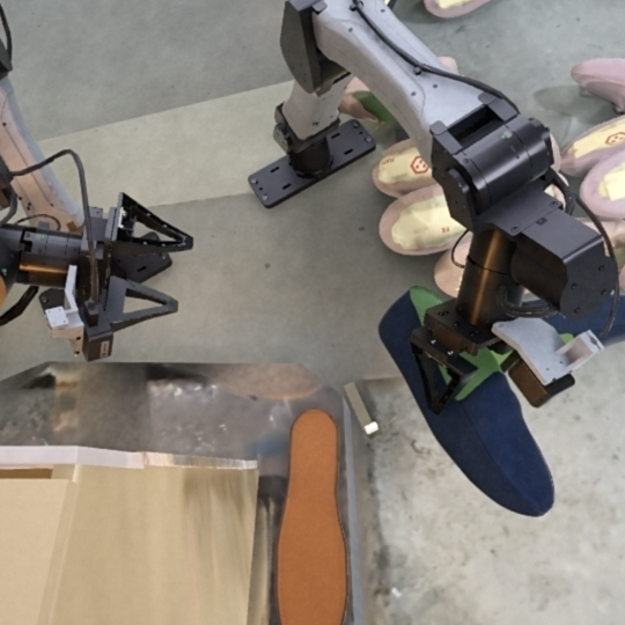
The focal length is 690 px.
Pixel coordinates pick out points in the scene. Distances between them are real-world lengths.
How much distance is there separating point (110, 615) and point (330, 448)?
414mm

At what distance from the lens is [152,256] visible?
3.403ft

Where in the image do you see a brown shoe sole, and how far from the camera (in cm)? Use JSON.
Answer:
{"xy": [299, 538], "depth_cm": 75.5}

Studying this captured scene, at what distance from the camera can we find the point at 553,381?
572mm

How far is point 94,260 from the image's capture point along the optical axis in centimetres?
58.7

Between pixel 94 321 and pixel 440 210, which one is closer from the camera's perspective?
pixel 94 321

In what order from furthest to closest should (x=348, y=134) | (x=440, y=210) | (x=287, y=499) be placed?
(x=348, y=134)
(x=440, y=210)
(x=287, y=499)

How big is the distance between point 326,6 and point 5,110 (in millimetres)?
430

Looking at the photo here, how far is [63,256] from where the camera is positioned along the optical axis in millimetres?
662

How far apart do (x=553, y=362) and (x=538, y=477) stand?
127 millimetres

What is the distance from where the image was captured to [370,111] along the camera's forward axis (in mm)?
1051

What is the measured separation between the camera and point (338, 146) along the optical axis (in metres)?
1.07

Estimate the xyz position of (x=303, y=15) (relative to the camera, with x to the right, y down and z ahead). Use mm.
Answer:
(-8, -264, 611)

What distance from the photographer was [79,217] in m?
0.90

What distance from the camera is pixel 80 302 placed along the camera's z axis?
691 millimetres

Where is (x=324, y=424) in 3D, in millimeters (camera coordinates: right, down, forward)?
(14, 128, 798)

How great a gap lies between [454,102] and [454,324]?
7.53 inches

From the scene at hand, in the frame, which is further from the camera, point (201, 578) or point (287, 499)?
point (287, 499)
